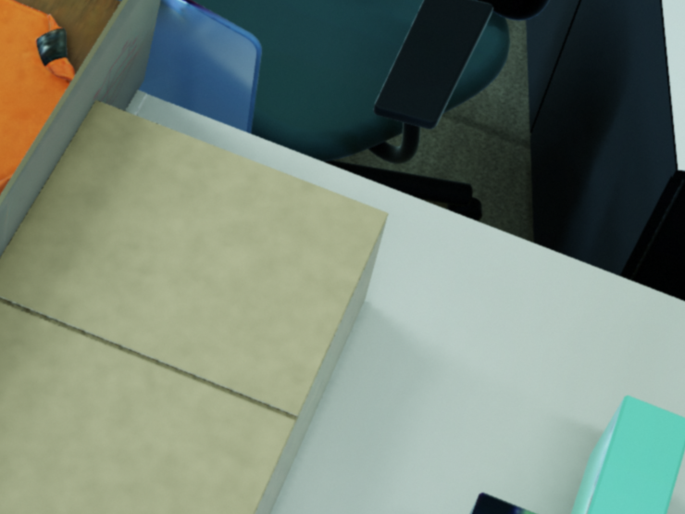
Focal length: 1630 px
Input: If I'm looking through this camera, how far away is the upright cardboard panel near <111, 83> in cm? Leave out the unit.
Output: 171
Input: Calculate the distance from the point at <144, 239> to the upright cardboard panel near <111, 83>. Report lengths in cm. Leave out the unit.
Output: 21
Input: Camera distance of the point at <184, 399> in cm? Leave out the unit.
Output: 150
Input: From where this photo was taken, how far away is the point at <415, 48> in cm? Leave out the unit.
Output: 190
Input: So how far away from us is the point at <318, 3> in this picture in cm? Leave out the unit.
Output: 213
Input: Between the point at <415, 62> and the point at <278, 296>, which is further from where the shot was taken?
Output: point at <415, 62>
